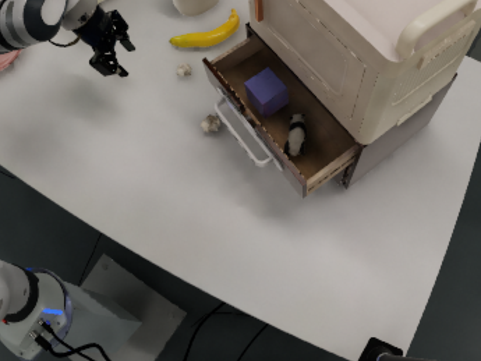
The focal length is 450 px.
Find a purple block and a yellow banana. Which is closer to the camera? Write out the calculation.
Purple block: pixel (264, 98), depth ≈ 83.4 cm
Yellow banana: pixel (215, 35), depth ≈ 108.8 cm
Comparison: 83.4 < 108.8
Closer: purple block
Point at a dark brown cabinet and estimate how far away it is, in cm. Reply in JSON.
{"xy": [250, 57], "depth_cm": 94.4}
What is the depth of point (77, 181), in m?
0.953
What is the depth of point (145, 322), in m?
1.499
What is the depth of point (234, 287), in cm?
86.0
